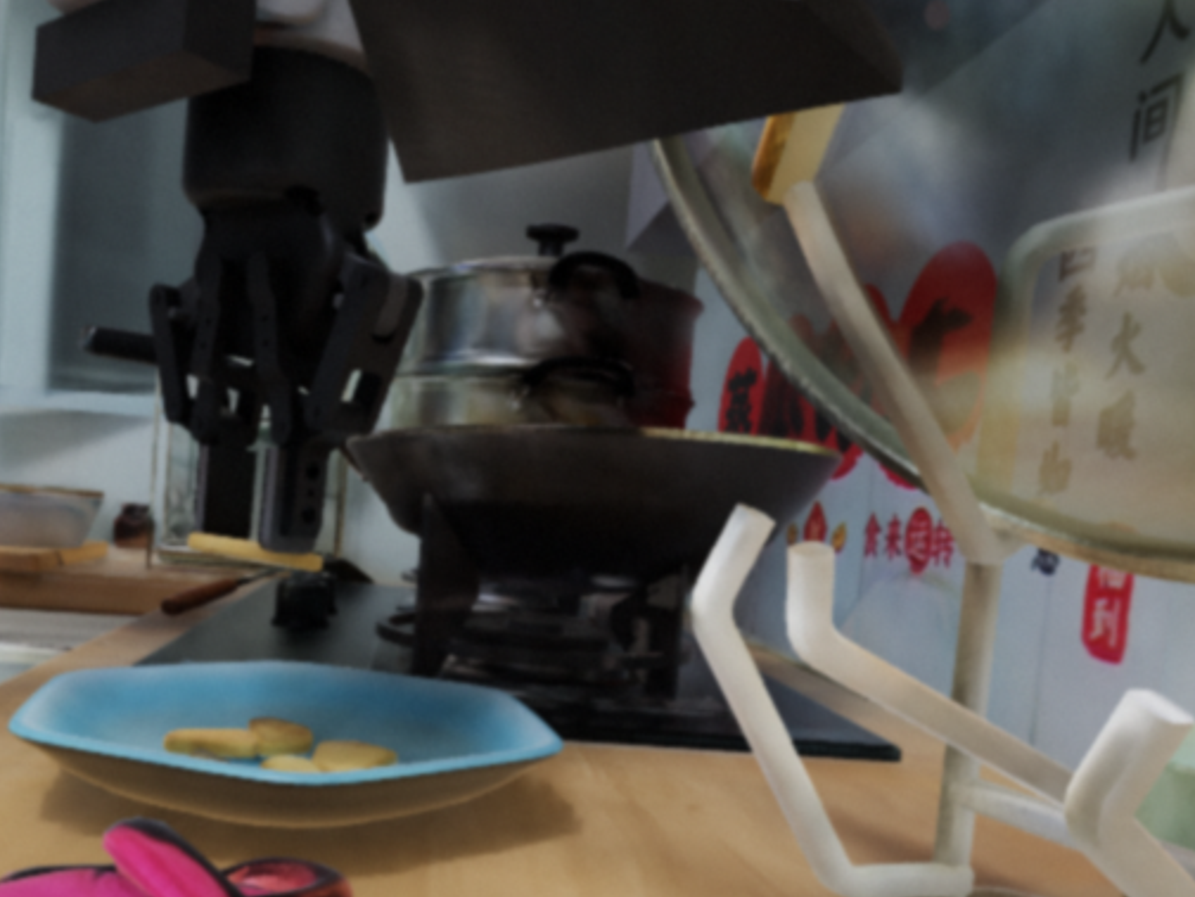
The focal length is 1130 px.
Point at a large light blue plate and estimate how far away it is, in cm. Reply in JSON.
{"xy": [126, 751], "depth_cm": 35.6}
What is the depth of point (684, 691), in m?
0.703
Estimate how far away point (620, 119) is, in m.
0.260
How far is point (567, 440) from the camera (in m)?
0.589
